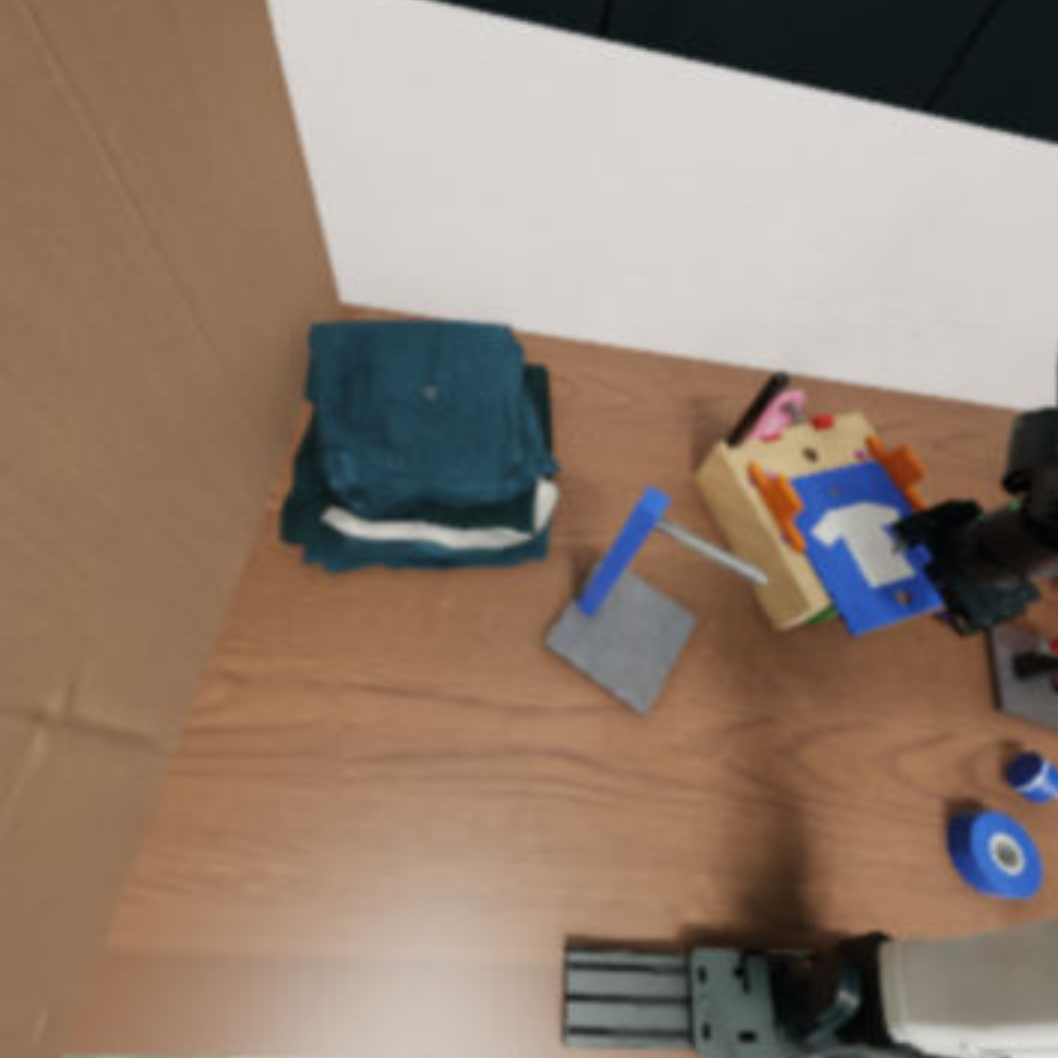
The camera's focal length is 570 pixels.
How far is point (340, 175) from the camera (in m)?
0.676
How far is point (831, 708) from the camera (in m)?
0.643
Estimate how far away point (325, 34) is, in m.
0.557
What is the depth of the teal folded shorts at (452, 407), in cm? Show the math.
True size ~ 24.5 cm
Edge pixels: (318, 422), (529, 400)
Size in the image = sqrt((529 - 318)**2 + (422 - 400)**2) = 212 px
Distance from the camera = focal length * true size / size in the image = 570 * 24.5 / 212 = 65.9 cm
